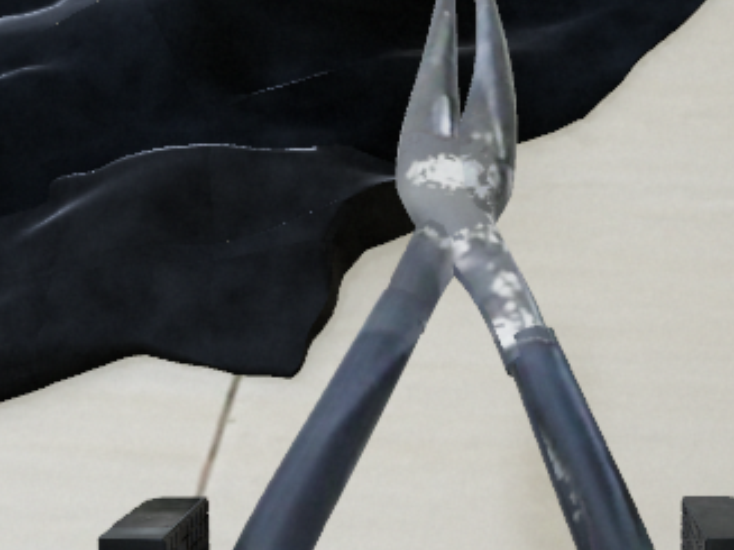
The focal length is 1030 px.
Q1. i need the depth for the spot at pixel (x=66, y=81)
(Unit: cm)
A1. ~32.8 cm

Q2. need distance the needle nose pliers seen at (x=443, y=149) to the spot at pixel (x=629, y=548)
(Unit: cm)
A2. ~7.7 cm

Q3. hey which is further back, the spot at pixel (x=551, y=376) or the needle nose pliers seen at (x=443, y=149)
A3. The needle nose pliers seen at (x=443, y=149)

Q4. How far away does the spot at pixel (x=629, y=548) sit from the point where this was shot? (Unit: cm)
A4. ~13.0 cm

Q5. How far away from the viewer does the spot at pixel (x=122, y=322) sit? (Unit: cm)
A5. ~29.3 cm

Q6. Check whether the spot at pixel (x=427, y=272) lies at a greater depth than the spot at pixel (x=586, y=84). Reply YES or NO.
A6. NO

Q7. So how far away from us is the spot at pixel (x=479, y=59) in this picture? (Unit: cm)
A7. ~19.3 cm

